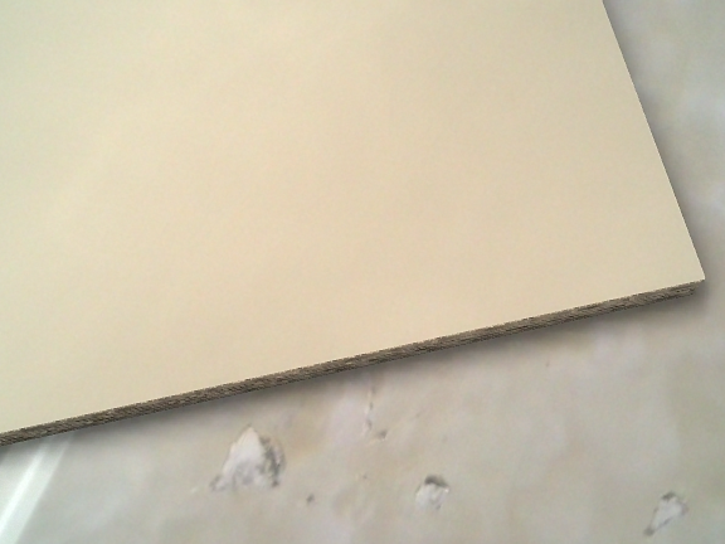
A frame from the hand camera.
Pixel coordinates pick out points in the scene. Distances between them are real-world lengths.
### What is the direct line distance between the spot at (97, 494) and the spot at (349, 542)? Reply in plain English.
In the real scene, the spot at (97, 494) and the spot at (349, 542) are separated by 0.059m, point to point.

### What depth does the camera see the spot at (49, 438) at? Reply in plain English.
The spot at (49, 438) has a depth from the camera of 0.233m.

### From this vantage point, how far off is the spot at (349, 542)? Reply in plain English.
Seen from the camera, the spot at (349, 542) lies at a depth of 0.225m.

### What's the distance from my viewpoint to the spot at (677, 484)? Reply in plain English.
Relative to the camera, the spot at (677, 484) sits at a depth of 0.229m.

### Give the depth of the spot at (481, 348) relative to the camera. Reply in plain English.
By my estimate, the spot at (481, 348) is 0.241m from the camera.

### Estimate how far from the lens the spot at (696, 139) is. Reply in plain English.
From the viewpoint of this photo, the spot at (696, 139) is 0.261m away.

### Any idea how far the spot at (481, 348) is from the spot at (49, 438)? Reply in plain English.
Going straight from the spot at (481, 348) to the spot at (49, 438) covers 0.105m.

